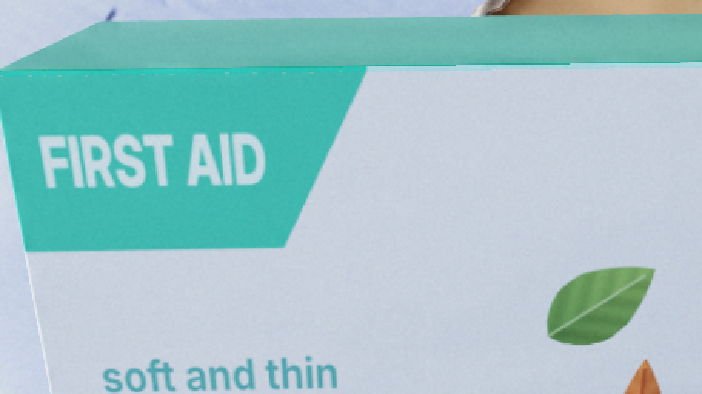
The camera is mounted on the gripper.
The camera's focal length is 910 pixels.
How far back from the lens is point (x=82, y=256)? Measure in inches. Approx. 3.1 in.
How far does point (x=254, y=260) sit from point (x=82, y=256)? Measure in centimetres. Approx. 1.5 cm.
